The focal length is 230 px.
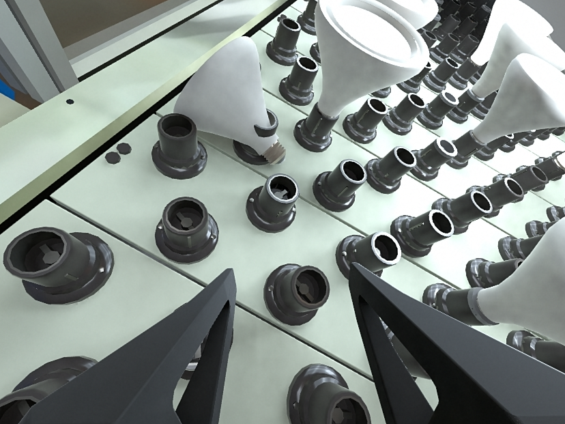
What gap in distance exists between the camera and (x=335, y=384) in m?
0.19

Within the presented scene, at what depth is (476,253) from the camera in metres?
0.35

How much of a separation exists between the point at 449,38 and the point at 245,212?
698 mm

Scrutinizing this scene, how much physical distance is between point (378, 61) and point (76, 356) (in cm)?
33.2

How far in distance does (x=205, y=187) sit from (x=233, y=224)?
55 millimetres

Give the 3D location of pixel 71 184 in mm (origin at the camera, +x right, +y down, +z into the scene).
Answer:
(-207, -27, 219)

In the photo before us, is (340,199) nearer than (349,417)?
No

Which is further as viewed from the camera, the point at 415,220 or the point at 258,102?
the point at 415,220

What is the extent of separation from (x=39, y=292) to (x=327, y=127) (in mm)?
334

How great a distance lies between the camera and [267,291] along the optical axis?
225 mm

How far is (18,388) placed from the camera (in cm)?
14.6

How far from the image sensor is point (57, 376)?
14.7cm

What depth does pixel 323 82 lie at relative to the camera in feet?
0.89

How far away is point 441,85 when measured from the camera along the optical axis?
21.19 inches

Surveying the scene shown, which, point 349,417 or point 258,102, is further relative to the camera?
point 258,102

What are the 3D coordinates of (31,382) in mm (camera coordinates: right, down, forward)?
(-163, 110, 143)

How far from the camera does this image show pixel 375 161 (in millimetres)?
350
